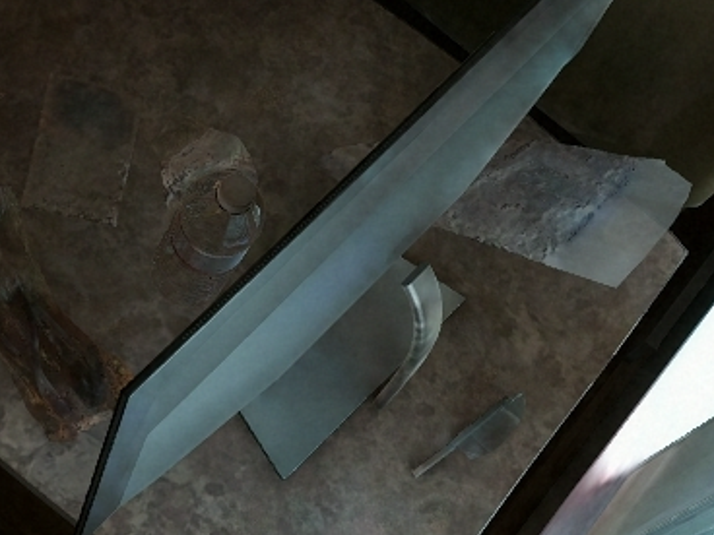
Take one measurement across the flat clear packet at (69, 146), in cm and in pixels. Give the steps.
Real size ~ 8.1 cm
Edges: (35, 139), (129, 160)
Apparent size = sqrt((129 - 35)**2 + (160 - 139)**2) = 96 px
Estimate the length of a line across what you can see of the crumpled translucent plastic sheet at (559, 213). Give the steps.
Real size ~ 10.7 cm
Edges: (543, 265), (580, 147)
Apparent size = sqrt((580 - 543)**2 + (265 - 147)**2) = 124 px
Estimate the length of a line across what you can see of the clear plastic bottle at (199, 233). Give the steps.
Real size ~ 6.4 cm
Edges: (172, 215), (240, 260)
Apparent size = sqrt((240 - 172)**2 + (260 - 215)**2) = 82 px
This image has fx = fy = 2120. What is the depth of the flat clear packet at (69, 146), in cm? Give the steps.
Distance = focal length * real size / apparent size = 2120 * 8.1 / 96 = 178.9 cm
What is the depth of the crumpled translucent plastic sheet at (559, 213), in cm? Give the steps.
Distance = focal length * real size / apparent size = 2120 * 10.7 / 124 = 182.9 cm
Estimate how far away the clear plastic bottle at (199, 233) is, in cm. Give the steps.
Distance = focal length * real size / apparent size = 2120 * 6.4 / 82 = 165.5 cm
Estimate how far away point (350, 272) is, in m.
1.54
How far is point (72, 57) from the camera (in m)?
1.81
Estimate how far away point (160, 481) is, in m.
1.73
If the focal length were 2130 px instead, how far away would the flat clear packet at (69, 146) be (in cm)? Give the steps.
Distance = focal length * real size / apparent size = 2130 * 8.1 / 96 = 179.7 cm
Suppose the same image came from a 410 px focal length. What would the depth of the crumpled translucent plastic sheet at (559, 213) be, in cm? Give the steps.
Distance = focal length * real size / apparent size = 410 * 10.7 / 124 = 35.4 cm
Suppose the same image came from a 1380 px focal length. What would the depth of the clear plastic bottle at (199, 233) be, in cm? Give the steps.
Distance = focal length * real size / apparent size = 1380 * 6.4 / 82 = 107.7 cm
